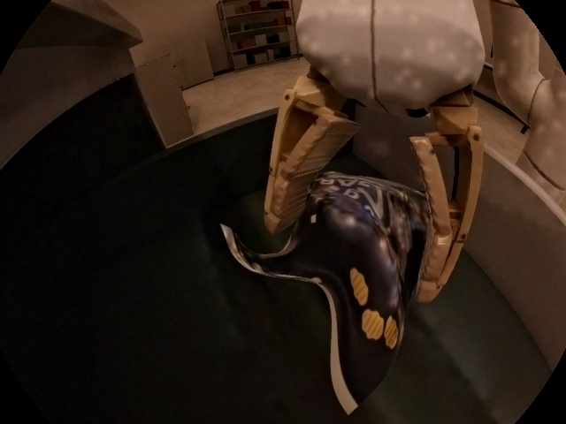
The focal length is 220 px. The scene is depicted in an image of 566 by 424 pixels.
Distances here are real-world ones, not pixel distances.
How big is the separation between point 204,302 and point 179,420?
118 millimetres

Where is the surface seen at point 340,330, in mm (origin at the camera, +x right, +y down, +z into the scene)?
(24, 49, 79)

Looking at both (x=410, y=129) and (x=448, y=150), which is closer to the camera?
(x=448, y=150)

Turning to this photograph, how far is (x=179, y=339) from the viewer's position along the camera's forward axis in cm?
15.7

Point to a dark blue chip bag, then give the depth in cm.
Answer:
(348, 260), 8.7 cm

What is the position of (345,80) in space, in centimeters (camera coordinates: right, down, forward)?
(2.5, -5.3, 7.4)

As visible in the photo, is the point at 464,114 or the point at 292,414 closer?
the point at 464,114

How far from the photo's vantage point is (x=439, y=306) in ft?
0.478

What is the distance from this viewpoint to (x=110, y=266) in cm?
21.8

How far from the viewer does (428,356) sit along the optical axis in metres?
0.120

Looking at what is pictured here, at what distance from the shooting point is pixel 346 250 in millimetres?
85

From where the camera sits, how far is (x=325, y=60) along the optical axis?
0.073 metres

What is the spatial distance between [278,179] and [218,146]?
0.122 metres

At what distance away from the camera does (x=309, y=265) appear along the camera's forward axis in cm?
10.0

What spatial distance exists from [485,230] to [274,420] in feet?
0.811

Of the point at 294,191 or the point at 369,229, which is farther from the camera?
the point at 294,191

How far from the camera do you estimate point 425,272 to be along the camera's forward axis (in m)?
0.084

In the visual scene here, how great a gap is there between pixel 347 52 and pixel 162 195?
221 millimetres
